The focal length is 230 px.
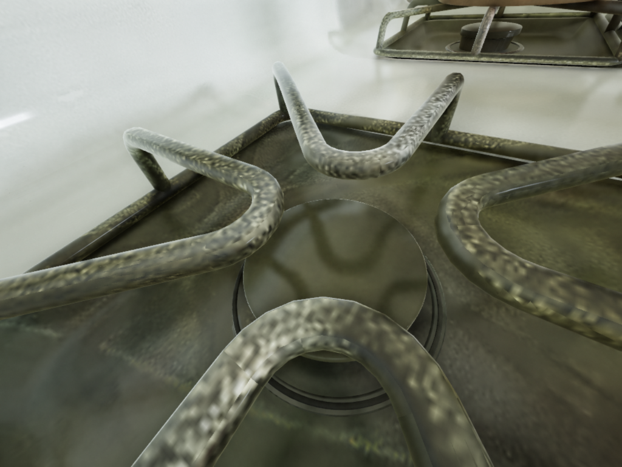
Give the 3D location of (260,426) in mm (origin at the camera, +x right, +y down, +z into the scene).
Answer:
(-15, 56, 66)

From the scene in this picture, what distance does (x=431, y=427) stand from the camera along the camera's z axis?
0.081 ft

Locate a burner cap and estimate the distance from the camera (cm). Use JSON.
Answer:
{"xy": [502, 30], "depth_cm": 25.7}

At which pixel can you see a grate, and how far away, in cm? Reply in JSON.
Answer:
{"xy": [600, 4], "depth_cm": 18.3}

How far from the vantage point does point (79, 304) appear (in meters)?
0.091

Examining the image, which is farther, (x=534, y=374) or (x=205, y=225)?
(x=205, y=225)

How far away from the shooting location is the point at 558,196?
0.346ft

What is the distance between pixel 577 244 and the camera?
0.096 meters

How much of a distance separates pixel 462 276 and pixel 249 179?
9.0cm

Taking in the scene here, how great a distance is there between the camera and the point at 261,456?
6.2cm

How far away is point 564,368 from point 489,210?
69 millimetres

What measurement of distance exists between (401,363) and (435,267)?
0.077 metres

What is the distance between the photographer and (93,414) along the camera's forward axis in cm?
7.1

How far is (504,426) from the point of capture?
0.203 feet

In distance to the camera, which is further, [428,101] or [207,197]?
[207,197]

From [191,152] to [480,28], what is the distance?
0.943ft

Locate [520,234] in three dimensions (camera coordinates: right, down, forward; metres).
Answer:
(0.094, 0.000, 0.102)

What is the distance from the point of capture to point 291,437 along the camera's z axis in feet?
0.210

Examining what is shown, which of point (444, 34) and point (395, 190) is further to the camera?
point (444, 34)
